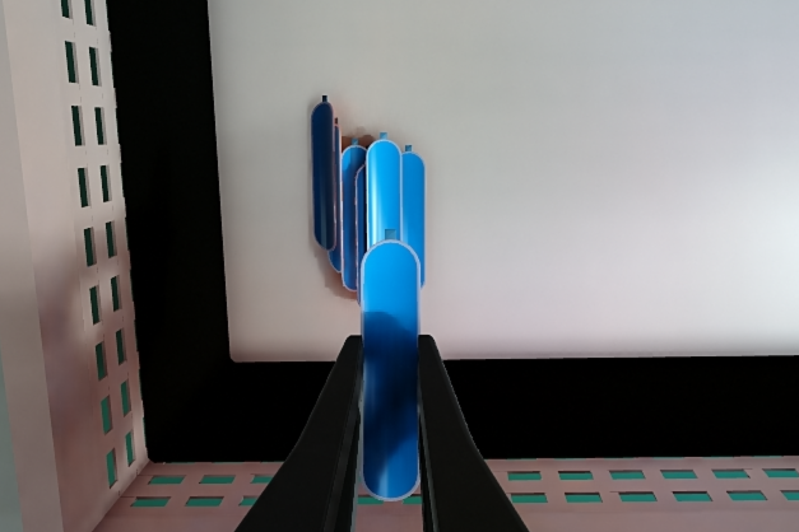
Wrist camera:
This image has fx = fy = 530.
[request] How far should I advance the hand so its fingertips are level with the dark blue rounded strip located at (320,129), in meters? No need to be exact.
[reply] 0.11 meters.
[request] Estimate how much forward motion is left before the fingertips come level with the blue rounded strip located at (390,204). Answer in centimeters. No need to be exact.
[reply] 9 centimeters.
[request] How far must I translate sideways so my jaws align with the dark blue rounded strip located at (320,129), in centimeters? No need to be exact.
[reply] Left: 3 centimeters.
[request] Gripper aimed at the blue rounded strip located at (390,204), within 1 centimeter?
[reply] No.
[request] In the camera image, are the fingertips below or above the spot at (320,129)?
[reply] Below.
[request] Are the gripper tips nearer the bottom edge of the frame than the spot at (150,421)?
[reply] No.
